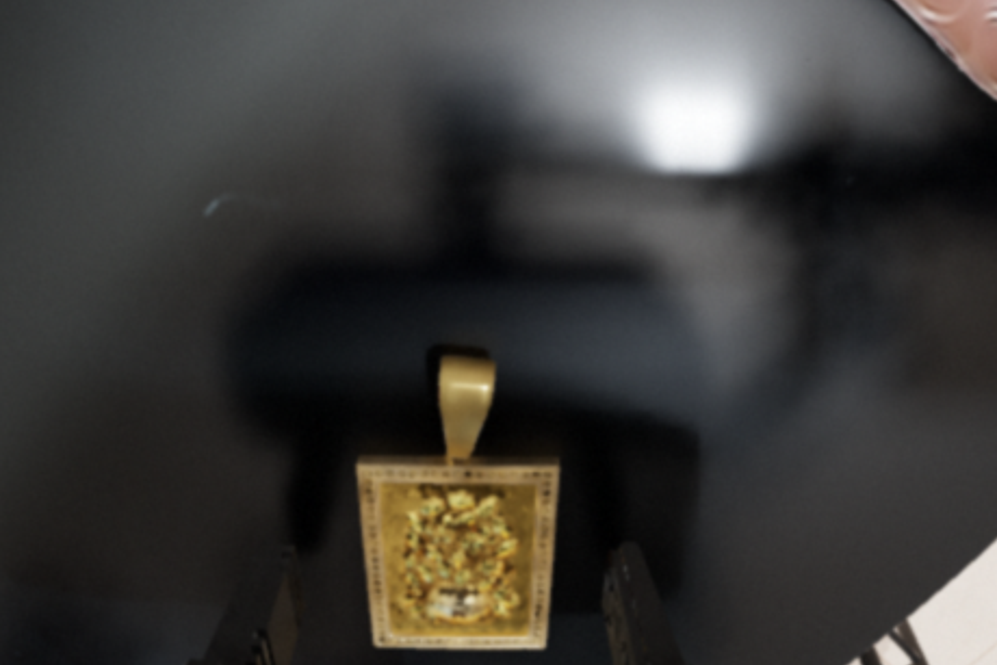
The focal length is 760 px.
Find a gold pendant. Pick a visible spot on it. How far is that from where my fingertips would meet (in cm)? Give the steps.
Where the fingertips would meet: pixel (448, 578), depth: about 14.5 cm
Gold pendant: pixel (488, 555), depth: about 14.8 cm
Forward = object depth - fingertip depth = 14.8 - 14.5 = 0.3 cm
Right of the fingertips: about 0.8 cm
Down from the fingertips: about -0.4 cm
Total distance = sqrt(forward^2 + right^2 + down^2) = sqrt(0.3^2 + 0.8^2 + (-0.4)^2) = 0.9 cm
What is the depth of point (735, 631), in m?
0.164
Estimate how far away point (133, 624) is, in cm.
16.4
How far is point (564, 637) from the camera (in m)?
0.164
